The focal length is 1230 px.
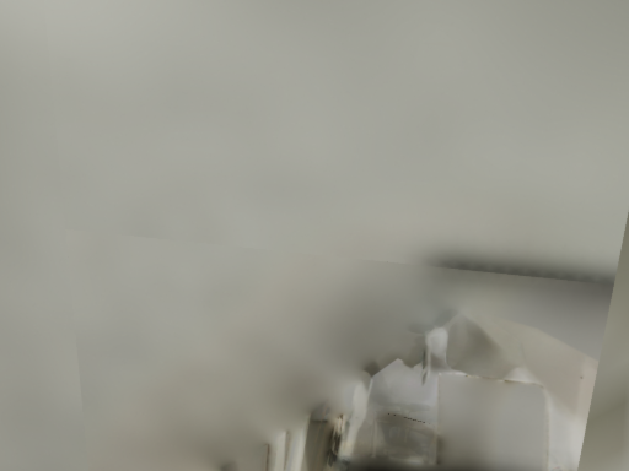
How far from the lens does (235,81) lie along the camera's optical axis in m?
2.324

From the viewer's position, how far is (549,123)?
89.85 inches

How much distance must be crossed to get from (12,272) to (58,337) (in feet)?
0.616

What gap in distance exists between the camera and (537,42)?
2199mm

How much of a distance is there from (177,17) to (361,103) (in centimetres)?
37.9

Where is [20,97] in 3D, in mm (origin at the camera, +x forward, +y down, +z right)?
(2407, -272, -579)

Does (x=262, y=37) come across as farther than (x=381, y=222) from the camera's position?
No

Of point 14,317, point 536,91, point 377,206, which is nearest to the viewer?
point 536,91

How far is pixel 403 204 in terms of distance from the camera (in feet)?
7.939

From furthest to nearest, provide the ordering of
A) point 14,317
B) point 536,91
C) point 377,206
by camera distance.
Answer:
point 14,317
point 377,206
point 536,91

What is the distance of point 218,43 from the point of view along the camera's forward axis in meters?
2.285

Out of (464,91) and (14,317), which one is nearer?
(464,91)

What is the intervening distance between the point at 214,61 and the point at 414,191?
1.520ft

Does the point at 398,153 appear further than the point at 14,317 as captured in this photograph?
No

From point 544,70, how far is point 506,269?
440 millimetres

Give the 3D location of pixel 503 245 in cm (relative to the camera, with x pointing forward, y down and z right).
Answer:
(244.1, 2.1, 37.3)

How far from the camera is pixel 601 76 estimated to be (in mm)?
2218

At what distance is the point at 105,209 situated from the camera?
2524 millimetres

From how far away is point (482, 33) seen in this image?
7.232 ft

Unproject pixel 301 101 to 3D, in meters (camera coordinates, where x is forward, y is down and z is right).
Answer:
(2.327, -0.255, -0.024)

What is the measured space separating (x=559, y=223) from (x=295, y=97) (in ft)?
1.867

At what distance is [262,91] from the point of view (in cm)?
232.7

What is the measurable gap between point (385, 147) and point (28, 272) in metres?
0.841
